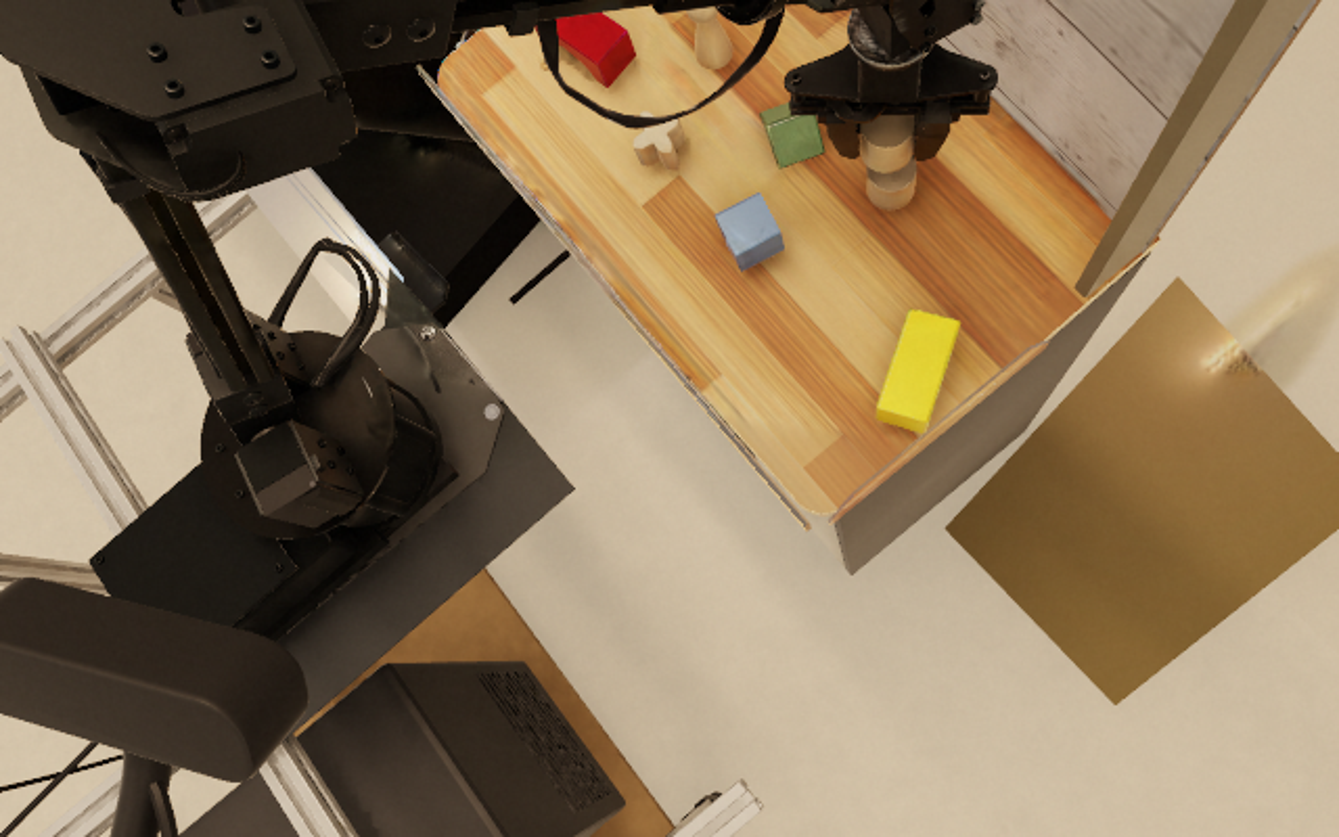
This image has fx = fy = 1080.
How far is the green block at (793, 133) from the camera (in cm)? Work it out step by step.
Actual size ~ 3.7 cm
Edges: (783, 104), (803, 160)
Size in pixels = sqrt((803 - 783)**2 + (160 - 104)**2) = 59 px
Depth = focal length * actual size / size in pixels = 1080 * 3.7 / 59 = 67.7 cm
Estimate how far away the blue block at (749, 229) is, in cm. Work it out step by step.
Actual size ~ 3.7 cm
Edges: (736, 203), (764, 259)
Size in pixels = sqrt((764 - 736)**2 + (259 - 203)**2) = 63 px
Depth = focal length * actual size / size in pixels = 1080 * 3.7 / 63 = 63.4 cm
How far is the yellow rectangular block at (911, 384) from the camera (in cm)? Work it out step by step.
Actual size ~ 6.5 cm
Edges: (898, 426), (935, 314)
Size in pixels = sqrt((935 - 898)**2 + (426 - 314)**2) = 118 px
Depth = focal length * actual size / size in pixels = 1080 * 6.5 / 118 = 59.5 cm
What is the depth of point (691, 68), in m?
0.69
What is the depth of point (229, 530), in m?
0.59
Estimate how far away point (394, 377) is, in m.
0.65
